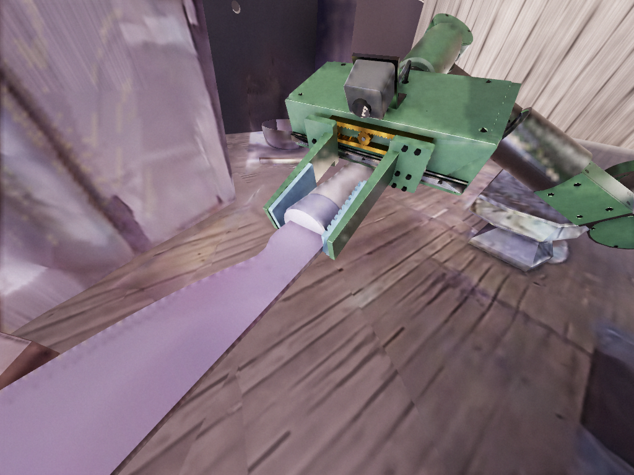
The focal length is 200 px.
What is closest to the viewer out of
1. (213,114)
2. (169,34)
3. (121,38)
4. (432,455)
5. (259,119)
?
(432,455)

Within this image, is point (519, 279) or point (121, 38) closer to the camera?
point (121, 38)

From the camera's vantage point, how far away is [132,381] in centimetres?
6.6

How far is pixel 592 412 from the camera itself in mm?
237

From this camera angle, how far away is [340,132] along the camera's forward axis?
6.26 inches

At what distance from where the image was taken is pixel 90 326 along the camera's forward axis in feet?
0.898

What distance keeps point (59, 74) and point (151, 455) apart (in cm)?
39.5

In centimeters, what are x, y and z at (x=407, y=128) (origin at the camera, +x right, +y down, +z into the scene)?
(5.9, -7.1, 12.7)

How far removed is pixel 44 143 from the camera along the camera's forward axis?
210mm

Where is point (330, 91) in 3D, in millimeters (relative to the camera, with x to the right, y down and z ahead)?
(11, -119, 159)

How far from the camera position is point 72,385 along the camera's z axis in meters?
0.064

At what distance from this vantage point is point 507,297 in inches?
13.99

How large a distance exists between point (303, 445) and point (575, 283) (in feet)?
1.896

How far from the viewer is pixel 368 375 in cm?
25.1

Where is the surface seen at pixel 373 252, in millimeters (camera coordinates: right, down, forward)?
(121, 31, 423)

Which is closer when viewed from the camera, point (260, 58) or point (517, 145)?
point (517, 145)

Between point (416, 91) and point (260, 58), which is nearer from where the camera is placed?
point (416, 91)

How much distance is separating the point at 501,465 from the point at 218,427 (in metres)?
0.294

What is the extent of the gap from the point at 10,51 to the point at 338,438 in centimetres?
48.6

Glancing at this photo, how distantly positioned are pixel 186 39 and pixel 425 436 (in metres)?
0.576

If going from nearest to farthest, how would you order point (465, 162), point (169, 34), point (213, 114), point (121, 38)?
point (465, 162)
point (121, 38)
point (169, 34)
point (213, 114)

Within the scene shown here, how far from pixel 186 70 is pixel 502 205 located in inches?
24.12

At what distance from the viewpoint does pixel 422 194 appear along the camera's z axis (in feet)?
2.107
